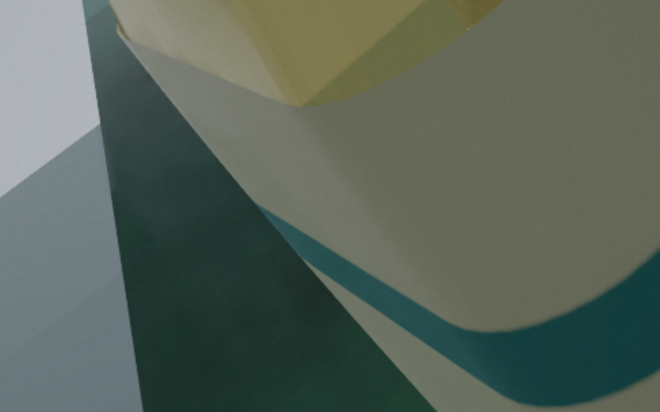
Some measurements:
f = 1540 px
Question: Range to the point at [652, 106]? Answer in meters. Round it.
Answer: It's roughly 0.11 m from the lens.

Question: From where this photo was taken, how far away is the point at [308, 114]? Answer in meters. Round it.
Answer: The depth is 0.11 m.

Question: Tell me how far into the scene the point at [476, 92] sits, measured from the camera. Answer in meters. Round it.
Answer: I'd estimate 0.10 m.

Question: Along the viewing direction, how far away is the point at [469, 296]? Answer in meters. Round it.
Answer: Estimated at 0.11 m.

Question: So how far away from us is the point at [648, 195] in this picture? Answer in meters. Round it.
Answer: Close to 0.11 m.

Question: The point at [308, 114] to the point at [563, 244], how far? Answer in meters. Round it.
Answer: Roughly 0.02 m in a straight line.

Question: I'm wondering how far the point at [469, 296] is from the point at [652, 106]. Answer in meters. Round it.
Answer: ~0.02 m

